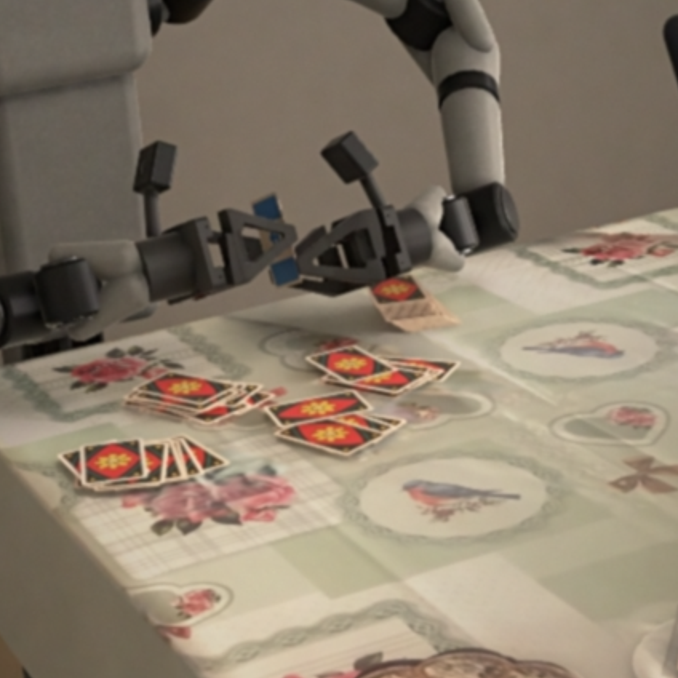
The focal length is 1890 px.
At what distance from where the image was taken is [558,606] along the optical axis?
1.301 metres

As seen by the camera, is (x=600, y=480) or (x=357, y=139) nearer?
(x=600, y=480)

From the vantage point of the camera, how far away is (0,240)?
6.575 feet

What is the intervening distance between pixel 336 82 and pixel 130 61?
67.20 inches

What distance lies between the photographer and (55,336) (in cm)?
204.5

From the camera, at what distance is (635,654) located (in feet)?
4.012

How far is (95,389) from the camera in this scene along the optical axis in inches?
69.61

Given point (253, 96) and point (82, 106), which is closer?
point (82, 106)

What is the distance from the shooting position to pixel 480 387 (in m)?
1.696

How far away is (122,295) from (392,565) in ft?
1.302

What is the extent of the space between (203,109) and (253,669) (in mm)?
2382

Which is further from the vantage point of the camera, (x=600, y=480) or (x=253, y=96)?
(x=253, y=96)

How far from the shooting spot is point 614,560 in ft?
4.461

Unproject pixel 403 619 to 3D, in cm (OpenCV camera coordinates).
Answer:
(4.4, 19.2, 129.9)

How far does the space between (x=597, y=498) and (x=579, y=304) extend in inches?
18.00

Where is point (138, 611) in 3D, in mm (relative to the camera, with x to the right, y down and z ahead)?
(-143, 194, 1345)

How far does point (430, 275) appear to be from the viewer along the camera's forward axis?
201.3 centimetres
